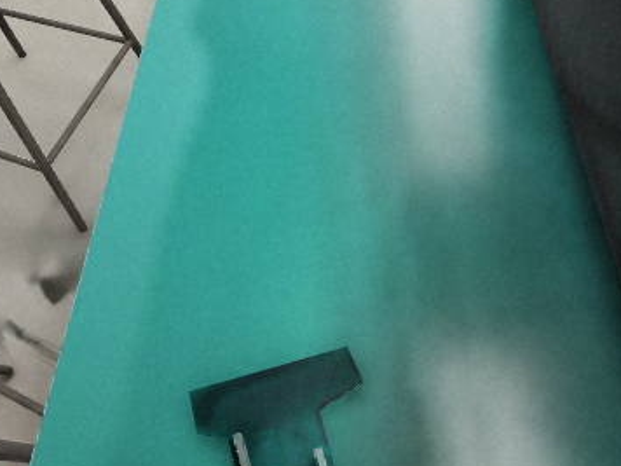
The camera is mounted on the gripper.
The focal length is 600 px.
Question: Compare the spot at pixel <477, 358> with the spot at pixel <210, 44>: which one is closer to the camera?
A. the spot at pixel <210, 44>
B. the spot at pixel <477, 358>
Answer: B

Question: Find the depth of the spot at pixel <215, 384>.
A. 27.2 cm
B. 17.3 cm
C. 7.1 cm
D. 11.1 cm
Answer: B

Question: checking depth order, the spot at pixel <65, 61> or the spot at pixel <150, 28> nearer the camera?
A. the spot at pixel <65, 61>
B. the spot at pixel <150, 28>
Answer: B

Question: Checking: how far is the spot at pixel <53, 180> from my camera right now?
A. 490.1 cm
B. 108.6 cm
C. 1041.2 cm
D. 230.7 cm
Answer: B

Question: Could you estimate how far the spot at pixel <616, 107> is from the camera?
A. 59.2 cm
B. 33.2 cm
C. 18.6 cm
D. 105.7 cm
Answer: C

